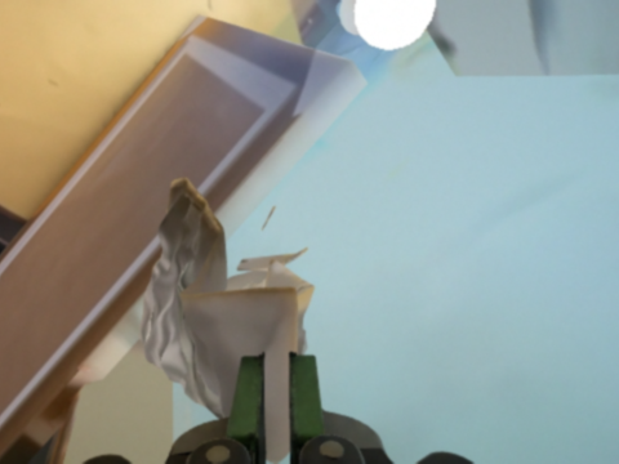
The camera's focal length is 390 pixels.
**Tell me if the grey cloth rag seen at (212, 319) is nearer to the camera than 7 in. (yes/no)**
yes

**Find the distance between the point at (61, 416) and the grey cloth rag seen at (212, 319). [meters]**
About 0.199 m apart.

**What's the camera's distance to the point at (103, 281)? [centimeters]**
About 27.7 cm.

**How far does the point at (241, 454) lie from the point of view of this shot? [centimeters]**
7.1 cm, roughly.

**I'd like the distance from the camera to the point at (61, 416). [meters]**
Depth: 0.238 m.

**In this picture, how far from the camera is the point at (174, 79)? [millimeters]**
Around 418 mm.

